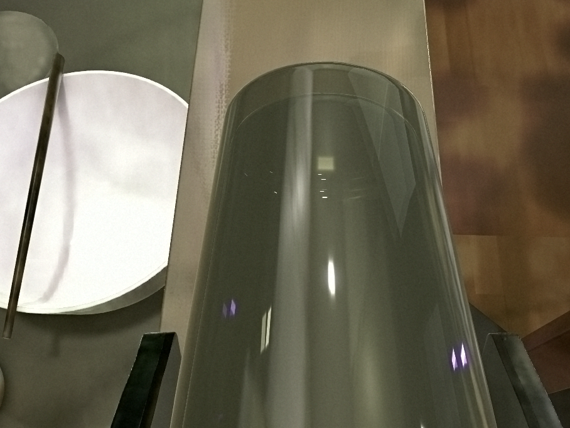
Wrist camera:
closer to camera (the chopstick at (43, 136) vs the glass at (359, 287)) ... The glass
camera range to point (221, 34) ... 9 in
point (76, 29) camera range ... 20 in
